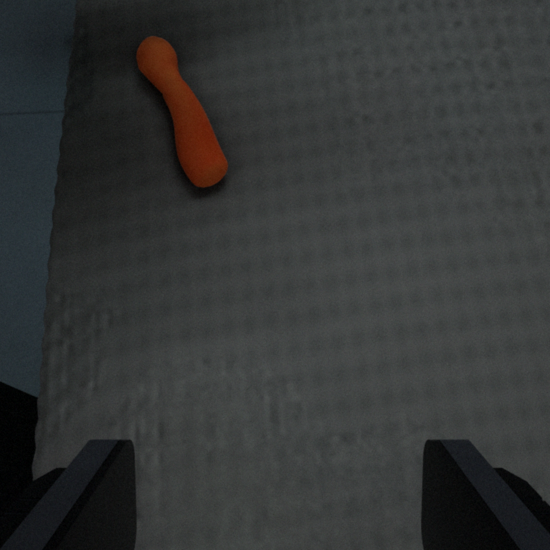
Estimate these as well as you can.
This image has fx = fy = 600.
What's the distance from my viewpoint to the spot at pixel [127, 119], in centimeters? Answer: Depth: 24.9 centimeters.
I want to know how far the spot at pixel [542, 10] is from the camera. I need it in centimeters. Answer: Looks like 27.0 centimeters.
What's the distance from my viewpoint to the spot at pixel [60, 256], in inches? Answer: The depth is 8.9 inches.
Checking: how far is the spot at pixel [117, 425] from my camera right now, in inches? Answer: About 8.1 inches.
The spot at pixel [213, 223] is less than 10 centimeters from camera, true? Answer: No
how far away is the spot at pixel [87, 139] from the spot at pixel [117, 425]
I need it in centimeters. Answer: About 11.6 centimeters.
